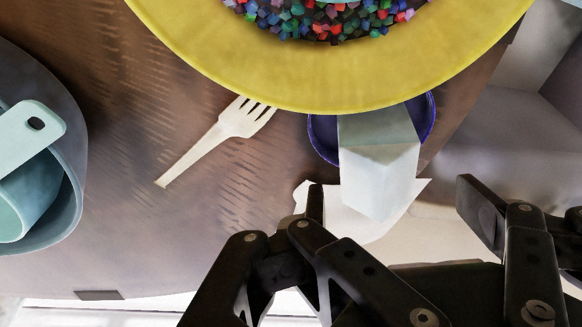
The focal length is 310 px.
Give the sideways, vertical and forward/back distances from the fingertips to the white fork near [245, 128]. left 90 mm, up 20 mm, forward 64 mm
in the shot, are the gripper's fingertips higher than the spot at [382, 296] yes
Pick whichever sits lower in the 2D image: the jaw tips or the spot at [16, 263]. the spot at [16, 263]
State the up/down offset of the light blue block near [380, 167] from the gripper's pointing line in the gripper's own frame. up 11 mm
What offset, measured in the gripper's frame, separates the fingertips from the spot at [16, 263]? left 364 mm, down 144 mm, forward 144 mm
